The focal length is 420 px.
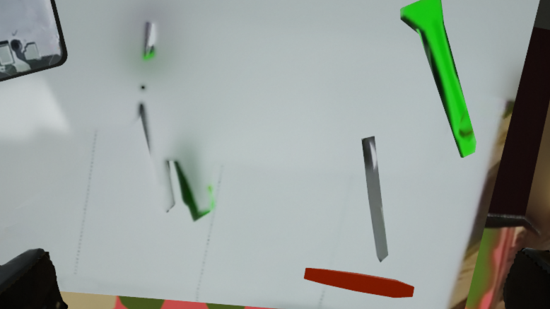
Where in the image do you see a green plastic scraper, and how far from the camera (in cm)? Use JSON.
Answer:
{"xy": [420, 13], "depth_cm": 31.6}

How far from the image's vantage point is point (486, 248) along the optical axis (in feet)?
1.716

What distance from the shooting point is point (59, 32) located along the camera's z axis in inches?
12.03

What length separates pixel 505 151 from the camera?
519mm

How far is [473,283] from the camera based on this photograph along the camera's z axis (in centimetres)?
52.5

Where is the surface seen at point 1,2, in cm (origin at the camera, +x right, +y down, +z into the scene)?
(-19.9, -11.1, 30.2)

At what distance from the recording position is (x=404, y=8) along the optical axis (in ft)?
1.035

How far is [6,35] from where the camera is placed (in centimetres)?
30.3

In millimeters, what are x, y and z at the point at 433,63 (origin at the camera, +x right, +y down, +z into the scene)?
(116, -66, 317)

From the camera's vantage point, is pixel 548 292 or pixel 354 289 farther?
pixel 354 289

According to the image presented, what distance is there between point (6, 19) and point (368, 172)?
0.949ft

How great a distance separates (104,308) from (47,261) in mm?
491

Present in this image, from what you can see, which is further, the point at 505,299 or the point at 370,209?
the point at 370,209

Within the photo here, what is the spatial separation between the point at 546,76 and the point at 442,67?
28.3 centimetres

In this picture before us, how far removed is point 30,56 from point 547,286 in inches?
13.22

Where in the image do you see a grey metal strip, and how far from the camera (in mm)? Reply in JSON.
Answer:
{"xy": [377, 217], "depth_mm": 320}

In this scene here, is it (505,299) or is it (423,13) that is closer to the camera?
(505,299)

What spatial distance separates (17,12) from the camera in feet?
0.992

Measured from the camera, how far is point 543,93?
1.697 ft
